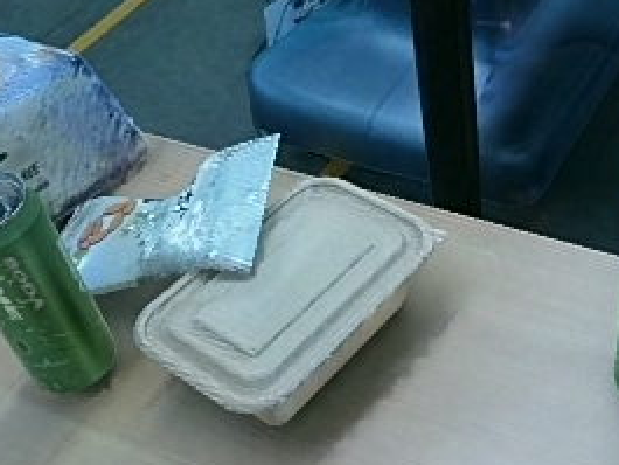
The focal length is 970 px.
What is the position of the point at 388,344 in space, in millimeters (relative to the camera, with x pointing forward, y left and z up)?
(628, -52, -74)

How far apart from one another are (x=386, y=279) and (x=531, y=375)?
0.109 meters

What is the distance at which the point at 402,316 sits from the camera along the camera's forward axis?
2.109 ft

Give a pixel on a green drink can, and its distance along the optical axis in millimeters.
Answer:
(68, 325), 609 millimeters

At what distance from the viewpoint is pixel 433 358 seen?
0.612 m

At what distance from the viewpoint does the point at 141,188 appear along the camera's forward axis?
791 mm

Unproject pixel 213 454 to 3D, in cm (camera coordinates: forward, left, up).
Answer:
(59.2, 5.8, -13.6)

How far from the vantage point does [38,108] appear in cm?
72.2

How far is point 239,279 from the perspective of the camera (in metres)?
0.609

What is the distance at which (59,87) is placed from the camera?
0.732 m

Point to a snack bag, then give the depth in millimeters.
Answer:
(234, 216), 633 millimeters

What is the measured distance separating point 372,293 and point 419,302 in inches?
2.85

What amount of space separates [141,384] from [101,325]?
0.046m

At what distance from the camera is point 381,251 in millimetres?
607

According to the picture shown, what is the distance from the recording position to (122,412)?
2.064ft
